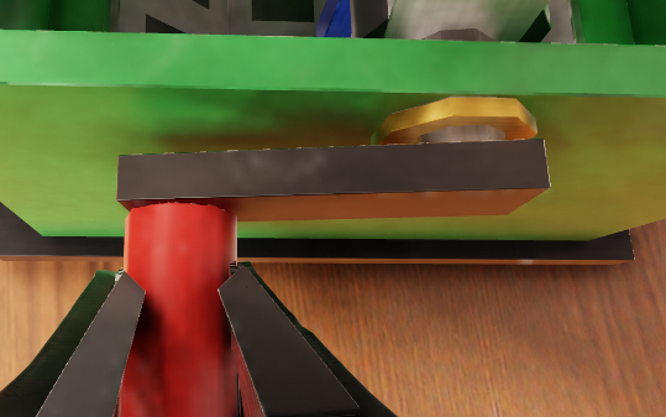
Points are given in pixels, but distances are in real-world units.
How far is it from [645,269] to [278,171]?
0.574 feet

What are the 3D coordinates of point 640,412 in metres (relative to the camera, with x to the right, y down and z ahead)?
(0.092, 0.063, 0.206)

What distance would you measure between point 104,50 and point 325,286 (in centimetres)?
12.9

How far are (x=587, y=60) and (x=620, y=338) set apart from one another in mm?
146

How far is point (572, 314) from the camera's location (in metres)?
0.209

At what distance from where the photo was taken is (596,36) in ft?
0.564

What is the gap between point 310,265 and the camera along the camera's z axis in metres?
0.192

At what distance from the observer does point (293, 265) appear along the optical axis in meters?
0.191

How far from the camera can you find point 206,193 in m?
0.082

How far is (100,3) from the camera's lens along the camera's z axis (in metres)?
0.142

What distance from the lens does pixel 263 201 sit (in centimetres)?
8.5

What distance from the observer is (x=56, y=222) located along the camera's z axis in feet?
0.482

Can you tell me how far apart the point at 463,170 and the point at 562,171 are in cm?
4.8

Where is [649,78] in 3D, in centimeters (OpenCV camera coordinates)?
(4.2, -1.8, 9.2)

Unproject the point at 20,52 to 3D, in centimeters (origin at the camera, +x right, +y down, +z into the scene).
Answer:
(-4.1, -2.1, 7.2)

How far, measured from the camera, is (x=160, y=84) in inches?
2.97
